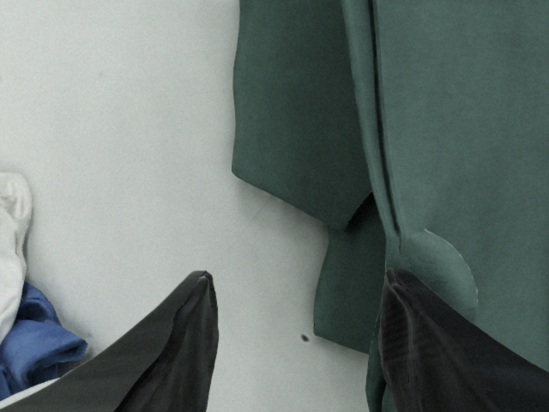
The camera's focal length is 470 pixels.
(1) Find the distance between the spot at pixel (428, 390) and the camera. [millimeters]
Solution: 82mm
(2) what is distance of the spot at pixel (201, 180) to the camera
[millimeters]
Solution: 269mm
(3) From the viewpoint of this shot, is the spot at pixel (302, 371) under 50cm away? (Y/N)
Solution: Y
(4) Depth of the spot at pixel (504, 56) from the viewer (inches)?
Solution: 5.8in
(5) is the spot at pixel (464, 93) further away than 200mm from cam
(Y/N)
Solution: N
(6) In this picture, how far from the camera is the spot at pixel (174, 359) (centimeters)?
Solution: 7.7cm
